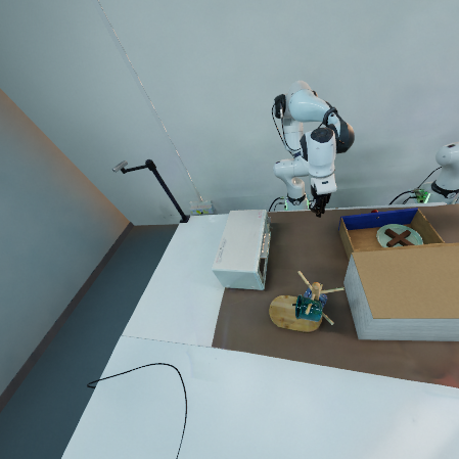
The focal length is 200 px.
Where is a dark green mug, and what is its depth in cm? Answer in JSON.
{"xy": [317, 315], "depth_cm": 61.4}
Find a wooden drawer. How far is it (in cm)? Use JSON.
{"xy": [354, 237], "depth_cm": 102.7}
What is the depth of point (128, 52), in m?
1.27
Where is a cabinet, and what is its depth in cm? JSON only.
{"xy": [427, 281], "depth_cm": 59.8}
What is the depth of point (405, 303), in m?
0.57
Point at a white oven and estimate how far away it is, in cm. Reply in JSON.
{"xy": [239, 259], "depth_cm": 85.0}
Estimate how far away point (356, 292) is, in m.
0.71
